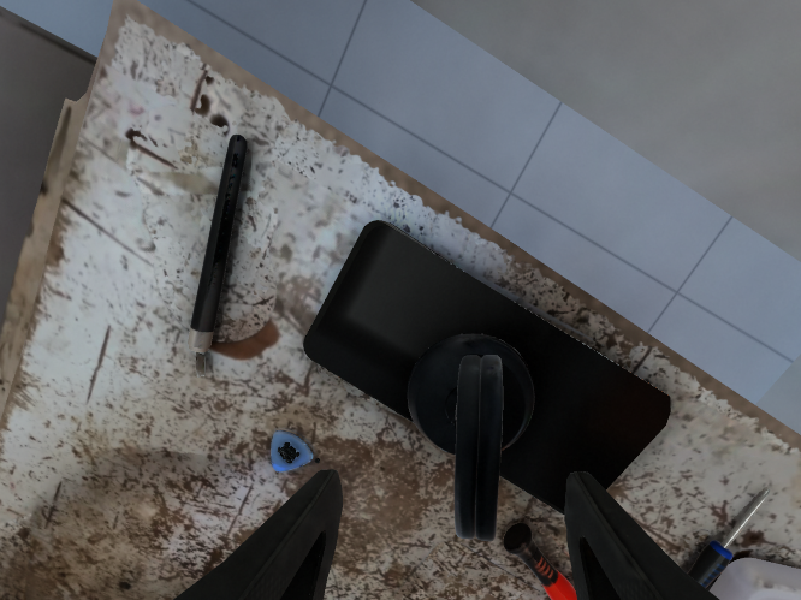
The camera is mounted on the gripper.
Which way, and how far, should the hand shift sideways to be centered on the black phone seen at 387,321?
1: 29 millimeters left
2: 29 millimeters right
Answer: 1
The blue pick, left of the hand or right of it?
1: left
2: right
Answer: 1
Could you tell me the side and height adjustment to line the gripper up with the black suction cup?
Answer: 3 millimeters right and 18 millimeters up
Need the left-right offset of pixel 529,390 wrt the fingertips.
1: 32 millimeters left
2: 32 millimeters right
Answer: 2
I'd like to know the vertical offset, gripper frame, from my fingers' line to the black phone seen at 387,321.
Answer: 13 millimeters up
